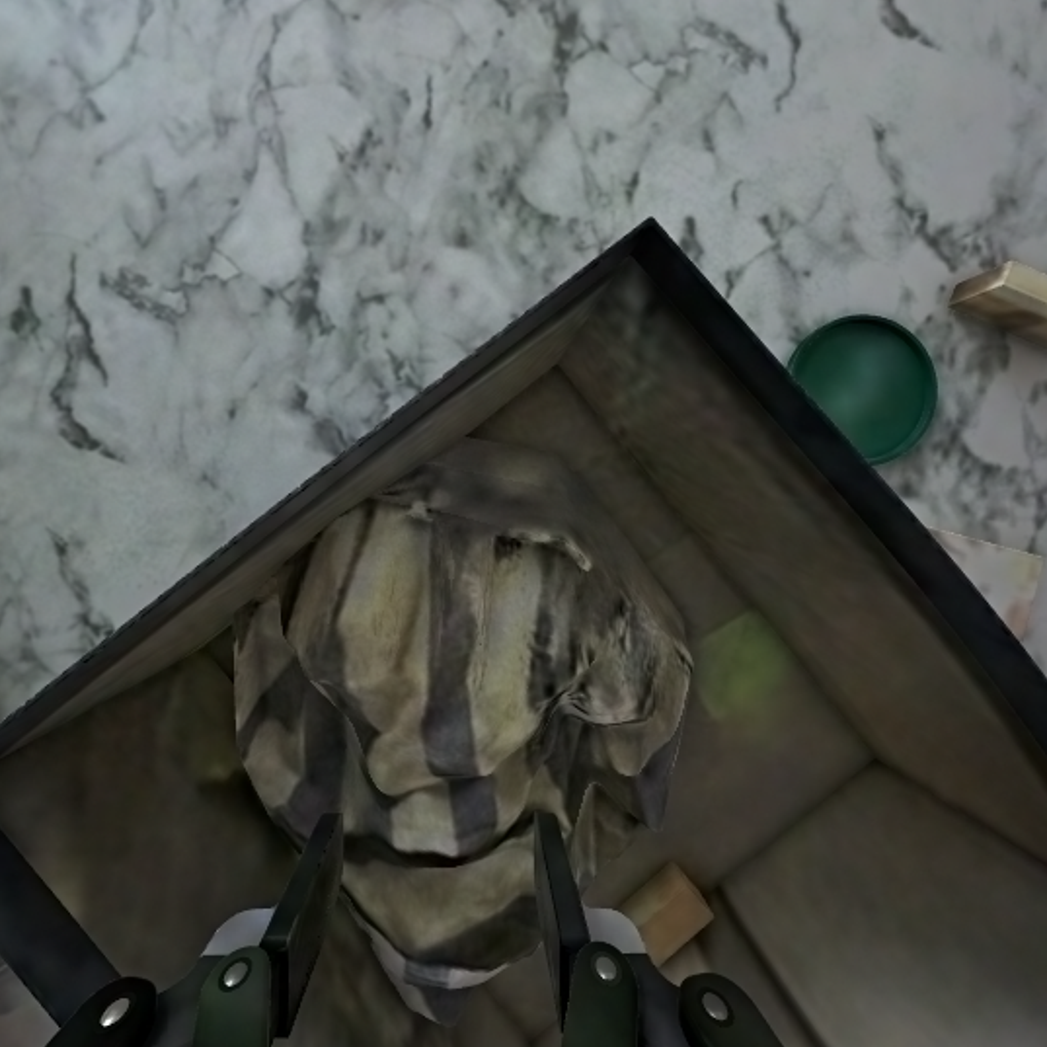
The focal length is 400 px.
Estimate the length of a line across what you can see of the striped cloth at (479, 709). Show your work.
Real size ≈ 21.9 cm
Edge pixels: (292, 846), (656, 581)
Size in pixels = √((656 - 292)² + (846 - 581)²) = 450 px
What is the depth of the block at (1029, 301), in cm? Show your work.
Real size ≈ 3.6 cm
Edge pixels: (1015, 336), (1042, 273)
Size in pixels = √((1042 - 1015)² + (336 - 273)²) = 69 px
Depth = focal length · real size / size in pixels = 400 · 3.6 / 69 = 20.9 cm
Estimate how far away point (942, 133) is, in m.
0.235
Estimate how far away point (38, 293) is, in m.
0.228
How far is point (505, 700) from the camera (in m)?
0.156
